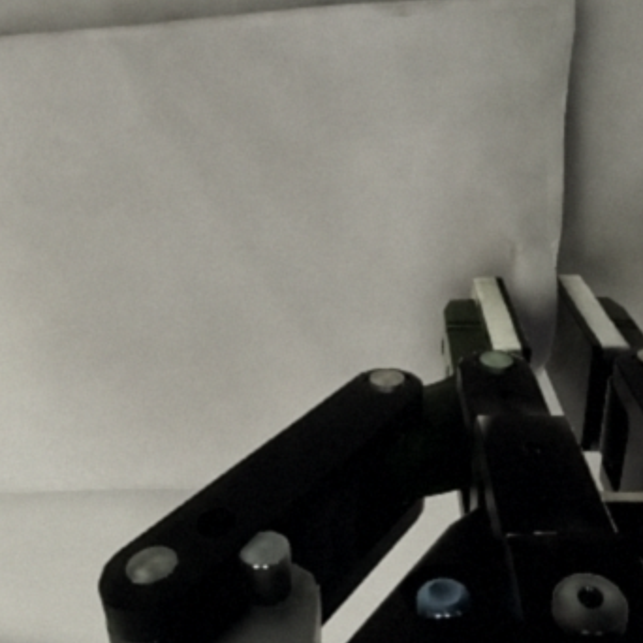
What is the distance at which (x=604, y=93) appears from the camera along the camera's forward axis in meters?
0.15

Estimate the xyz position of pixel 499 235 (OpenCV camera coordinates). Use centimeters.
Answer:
(3.7, -1.8, 15.2)

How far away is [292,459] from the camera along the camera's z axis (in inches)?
3.93

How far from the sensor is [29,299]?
0.631ft

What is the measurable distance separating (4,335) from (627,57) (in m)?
0.17

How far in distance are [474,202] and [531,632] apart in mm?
104

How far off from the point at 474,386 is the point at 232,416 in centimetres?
11.2

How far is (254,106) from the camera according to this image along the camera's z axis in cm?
15.5

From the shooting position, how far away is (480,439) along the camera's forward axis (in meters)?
0.09

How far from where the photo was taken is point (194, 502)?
9.2cm

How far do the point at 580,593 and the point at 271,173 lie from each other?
4.70 inches

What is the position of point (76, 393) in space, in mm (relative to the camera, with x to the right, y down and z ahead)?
(-70, 21, 212)

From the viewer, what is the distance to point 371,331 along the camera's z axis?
0.19 m

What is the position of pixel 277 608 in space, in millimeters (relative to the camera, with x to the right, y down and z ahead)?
(-5, 33, 85)

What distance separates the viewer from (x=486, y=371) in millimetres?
119

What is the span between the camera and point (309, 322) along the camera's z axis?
190mm
